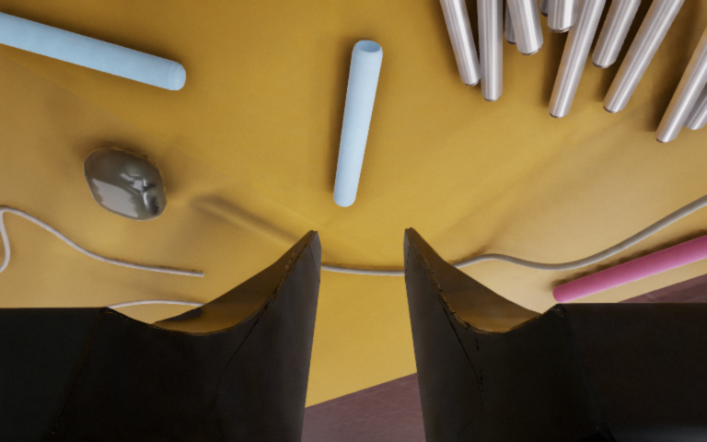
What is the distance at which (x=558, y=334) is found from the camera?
3.4 centimetres

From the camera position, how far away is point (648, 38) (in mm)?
162

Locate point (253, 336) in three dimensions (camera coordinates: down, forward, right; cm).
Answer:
(2.1, 7.7, -1.8)

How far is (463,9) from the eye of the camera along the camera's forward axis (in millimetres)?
162

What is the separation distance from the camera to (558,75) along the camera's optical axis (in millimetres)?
182

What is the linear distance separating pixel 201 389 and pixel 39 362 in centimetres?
2.5

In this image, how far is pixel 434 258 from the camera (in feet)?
0.361

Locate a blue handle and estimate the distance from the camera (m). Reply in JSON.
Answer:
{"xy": [362, 91], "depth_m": 0.192}

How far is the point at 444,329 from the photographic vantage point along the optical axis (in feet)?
0.265

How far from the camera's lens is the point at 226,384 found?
6.4 centimetres

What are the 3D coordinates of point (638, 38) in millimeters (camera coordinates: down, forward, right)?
(-72, 165, 112)

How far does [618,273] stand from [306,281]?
0.254 metres

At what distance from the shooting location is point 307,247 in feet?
0.416

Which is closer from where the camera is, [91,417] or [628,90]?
[91,417]

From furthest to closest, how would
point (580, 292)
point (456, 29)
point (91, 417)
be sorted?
point (580, 292) → point (456, 29) → point (91, 417)

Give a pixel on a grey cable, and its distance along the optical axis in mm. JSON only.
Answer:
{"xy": [516, 261], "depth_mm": 272}

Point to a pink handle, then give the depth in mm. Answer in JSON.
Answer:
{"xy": [699, 244], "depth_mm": 257}

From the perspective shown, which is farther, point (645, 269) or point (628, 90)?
point (645, 269)

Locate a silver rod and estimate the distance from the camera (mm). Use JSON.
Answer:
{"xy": [620, 17], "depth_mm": 158}

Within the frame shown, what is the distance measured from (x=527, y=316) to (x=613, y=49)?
149 millimetres

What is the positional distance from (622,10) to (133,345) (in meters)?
0.189
